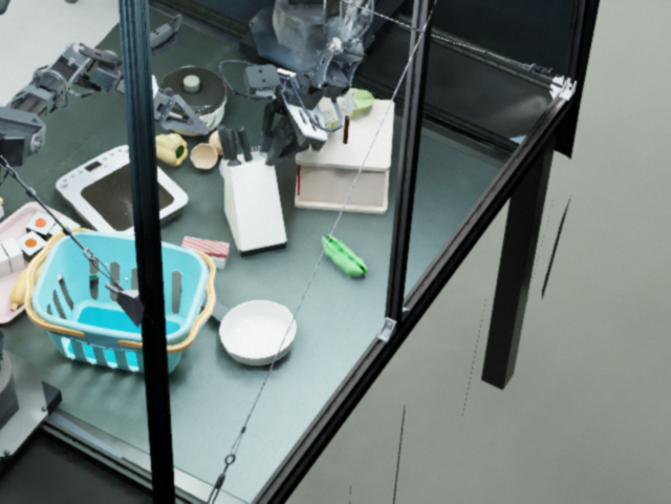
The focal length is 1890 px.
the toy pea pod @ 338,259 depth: 2.93 m.
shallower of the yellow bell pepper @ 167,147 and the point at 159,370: The point at 159,370.
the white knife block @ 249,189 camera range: 2.91 m.
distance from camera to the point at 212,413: 2.76 m.
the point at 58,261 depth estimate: 2.79 m.
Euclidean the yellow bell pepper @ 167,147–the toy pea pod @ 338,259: 0.35 m.
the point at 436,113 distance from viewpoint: 3.15 m.
